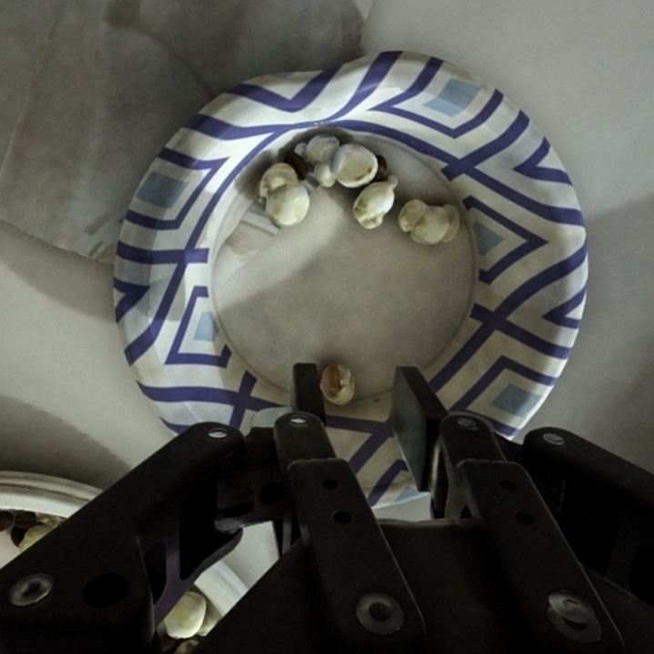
Which way, up or down in the wrist camera picture, should the jaws move so they point straight at pixel [317, 174]? -> up
Up or down, going by the wrist camera, to point the end effector at pixel [163, 46]? -> up
to point at pixel [600, 317] how must the gripper move in left right and up down -> right by 4.2 inches, up by 0.4 inches
The popcorn at [342, 391]: how far in front of the fingers, along the direction the hand points? -> ~1.0 inches
Is pixel [163, 46] located on the left relative to the gripper in this image? Reply YES or NO. -> YES
By how much should the gripper move forward to bring its tips level with pixel [163, 46]? -> ~1.5 inches
How far should I advance the hand so its fingertips are level with pixel [317, 174]? -> ~1.2 inches
